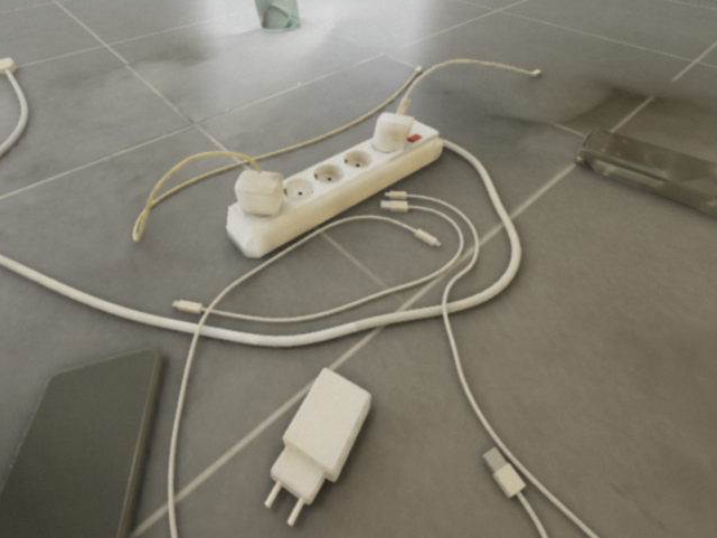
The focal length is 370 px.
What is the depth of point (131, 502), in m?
0.25
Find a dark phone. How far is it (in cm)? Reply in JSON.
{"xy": [697, 188], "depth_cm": 44.7}
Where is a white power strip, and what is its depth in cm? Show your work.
Pixel: (359, 173)
Edge pixels: (322, 162), (345, 208)
Apparent span = √((345 - 322)² + (208 - 162)²) = 51 px
Real span ≈ 6.6 cm
Depth = focal length · real span / apparent span = 370 · 6.6 / 51 = 47.9 cm
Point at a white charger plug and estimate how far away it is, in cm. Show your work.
Pixel: (309, 447)
Edge pixels: (284, 434), (343, 464)
Apparent span = √((343 - 284)² + (464 - 434)²) = 66 px
Real span ≈ 4.5 cm
Depth = focal length · real span / apparent span = 370 · 4.5 / 66 = 25.2 cm
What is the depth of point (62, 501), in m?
0.25
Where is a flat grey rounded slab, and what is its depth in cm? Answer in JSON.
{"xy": [79, 425], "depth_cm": 27.9}
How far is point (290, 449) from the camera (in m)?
0.26
